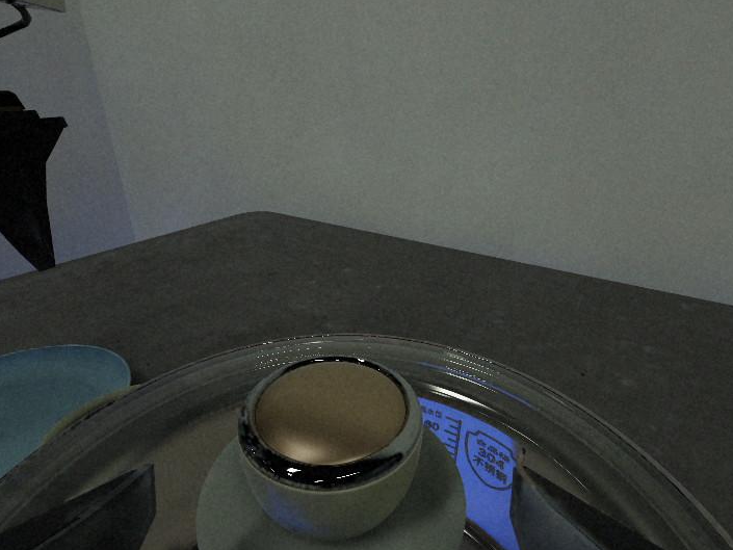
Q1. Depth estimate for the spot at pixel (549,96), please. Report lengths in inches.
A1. 23.8

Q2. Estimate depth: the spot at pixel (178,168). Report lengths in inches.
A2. 46.4

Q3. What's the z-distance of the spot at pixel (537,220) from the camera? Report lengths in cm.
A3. 67.3

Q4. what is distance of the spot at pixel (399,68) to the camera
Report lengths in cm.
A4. 71.6

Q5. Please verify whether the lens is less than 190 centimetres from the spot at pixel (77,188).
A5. Yes

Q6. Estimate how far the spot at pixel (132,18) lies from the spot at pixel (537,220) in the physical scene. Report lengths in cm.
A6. 113.5

